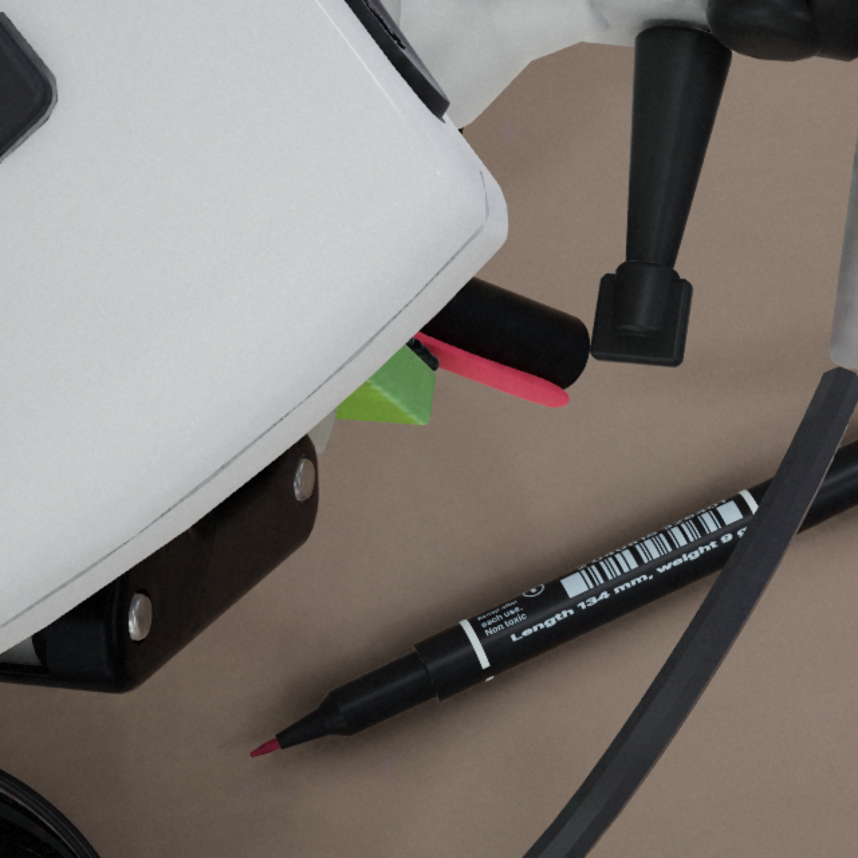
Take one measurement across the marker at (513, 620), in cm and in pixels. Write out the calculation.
Physical span ≈ 1.1 cm
Opposite edges: (504, 600), (532, 659)
Apparent span = sqrt((532 - 504)^2 + (659 - 600)^2) = 65 px
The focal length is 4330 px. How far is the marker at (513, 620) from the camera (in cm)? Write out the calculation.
Depth = focal length * physical span / apparent span = 4330 * 1.1 / 65 = 73.3 cm
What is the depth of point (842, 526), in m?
0.721
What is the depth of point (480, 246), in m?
0.338
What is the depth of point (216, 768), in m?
0.704
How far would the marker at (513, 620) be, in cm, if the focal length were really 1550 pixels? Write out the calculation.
Depth = focal length * physical span / apparent span = 1550 * 1.1 / 65 = 26.2 cm
